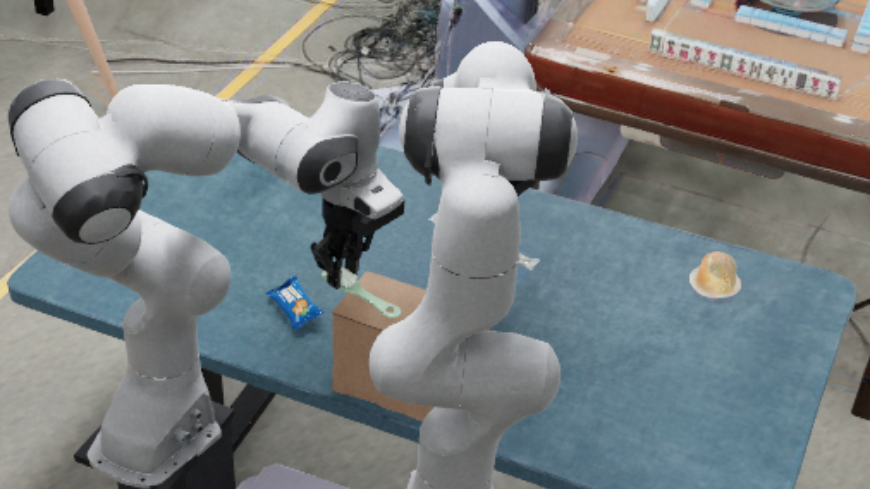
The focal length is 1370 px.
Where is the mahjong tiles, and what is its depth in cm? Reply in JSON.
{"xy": [757, 18], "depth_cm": 324.5}
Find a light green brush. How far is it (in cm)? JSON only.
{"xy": [348, 281], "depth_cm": 217.5}
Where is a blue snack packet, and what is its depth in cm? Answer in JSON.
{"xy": [300, 307], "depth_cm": 238.9}
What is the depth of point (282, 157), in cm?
193.1
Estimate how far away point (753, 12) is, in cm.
326.2
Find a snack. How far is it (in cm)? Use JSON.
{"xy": [717, 267], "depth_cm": 247.9}
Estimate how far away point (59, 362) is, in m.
3.411
